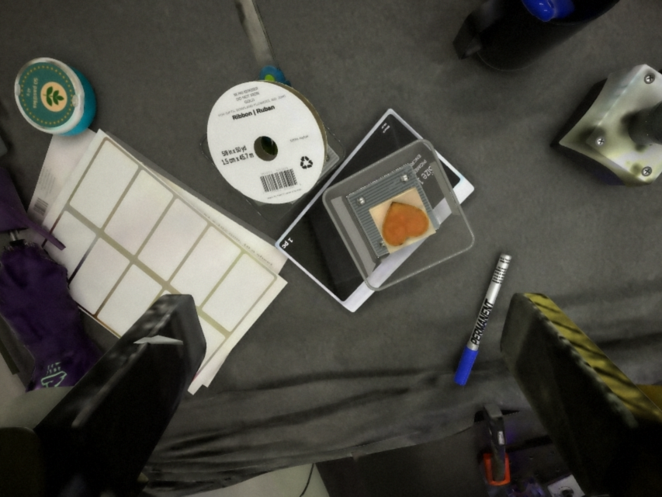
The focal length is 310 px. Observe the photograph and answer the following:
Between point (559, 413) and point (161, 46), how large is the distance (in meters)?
0.447

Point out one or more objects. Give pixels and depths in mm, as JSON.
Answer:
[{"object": "purple umbrella", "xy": [47, 323], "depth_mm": 395}, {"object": "emergency stop box", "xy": [604, 134], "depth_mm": 252}, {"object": "white disc", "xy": [271, 173], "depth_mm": 273}, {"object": "white label sheets", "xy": [133, 234], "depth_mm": 395}]

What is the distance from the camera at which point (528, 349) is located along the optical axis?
73mm

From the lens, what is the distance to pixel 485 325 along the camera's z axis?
345 millimetres

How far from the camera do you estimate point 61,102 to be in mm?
354

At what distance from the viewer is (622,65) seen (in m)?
0.286

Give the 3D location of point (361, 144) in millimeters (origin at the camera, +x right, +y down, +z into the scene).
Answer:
(33, -107, 321)

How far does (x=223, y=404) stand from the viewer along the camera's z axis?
43.4 cm

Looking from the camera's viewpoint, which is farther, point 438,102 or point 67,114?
point 67,114

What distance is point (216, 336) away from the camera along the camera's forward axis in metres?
0.407

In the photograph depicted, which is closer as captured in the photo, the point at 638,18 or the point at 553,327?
the point at 553,327

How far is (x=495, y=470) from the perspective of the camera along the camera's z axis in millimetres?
360

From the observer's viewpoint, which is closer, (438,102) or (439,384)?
(438,102)

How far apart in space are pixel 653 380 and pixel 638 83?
1.032 feet

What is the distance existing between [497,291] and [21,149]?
0.588 meters

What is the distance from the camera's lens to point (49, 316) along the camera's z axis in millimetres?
393

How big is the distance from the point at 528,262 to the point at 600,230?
0.259ft

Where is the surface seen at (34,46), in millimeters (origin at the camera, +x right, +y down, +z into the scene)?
(-332, -227, 371)
